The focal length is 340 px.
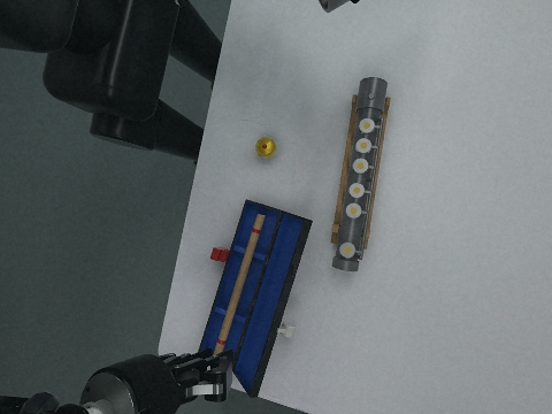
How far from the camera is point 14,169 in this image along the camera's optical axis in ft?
5.44

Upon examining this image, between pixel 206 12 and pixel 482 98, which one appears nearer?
pixel 482 98

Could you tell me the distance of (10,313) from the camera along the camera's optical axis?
160.7 centimetres

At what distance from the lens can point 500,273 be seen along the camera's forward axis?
0.46 metres

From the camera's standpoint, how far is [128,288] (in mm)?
1474

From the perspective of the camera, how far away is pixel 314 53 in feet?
1.76

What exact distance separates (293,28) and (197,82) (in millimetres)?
1016

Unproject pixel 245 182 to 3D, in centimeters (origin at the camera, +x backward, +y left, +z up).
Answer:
(-55.1, 4.9, 4.0)

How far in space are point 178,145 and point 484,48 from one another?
61.7cm

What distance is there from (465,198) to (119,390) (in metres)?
0.47

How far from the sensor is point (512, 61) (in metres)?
0.47

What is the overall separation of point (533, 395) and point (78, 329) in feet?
5.43

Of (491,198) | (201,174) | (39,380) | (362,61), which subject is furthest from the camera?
(39,380)

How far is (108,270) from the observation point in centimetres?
150.2

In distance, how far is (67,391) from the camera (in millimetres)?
1510

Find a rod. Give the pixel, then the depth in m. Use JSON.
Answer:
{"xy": [243, 276], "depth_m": 0.513}

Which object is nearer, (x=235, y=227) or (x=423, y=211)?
(x=423, y=211)

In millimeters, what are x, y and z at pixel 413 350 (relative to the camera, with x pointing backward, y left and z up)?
(-475, -198, -206)
